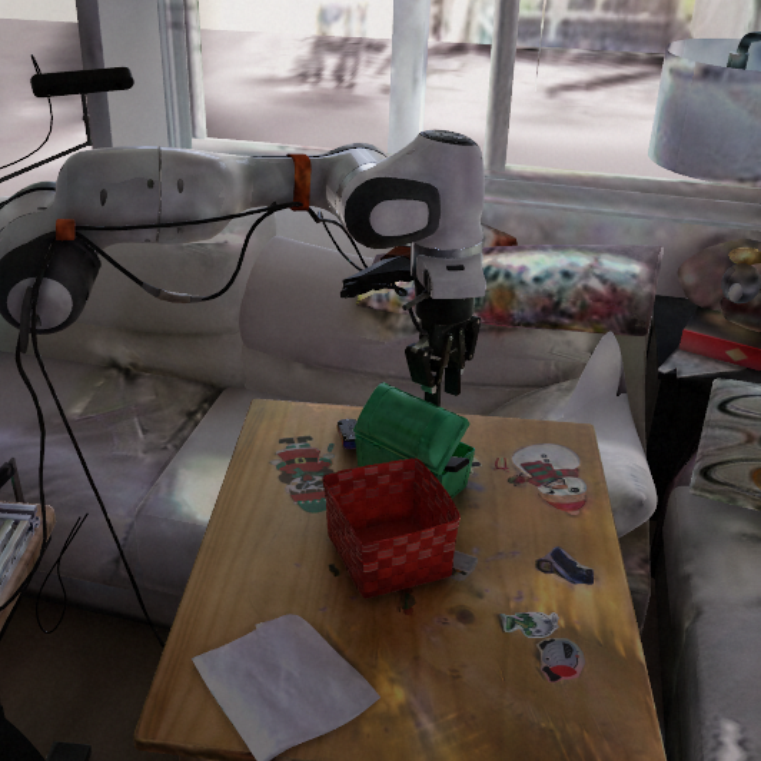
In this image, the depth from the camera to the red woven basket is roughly 104.4 cm.
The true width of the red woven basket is 15.6 cm.
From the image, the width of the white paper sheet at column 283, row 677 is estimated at 13.3 cm.
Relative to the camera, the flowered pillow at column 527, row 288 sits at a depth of 228.0 cm.
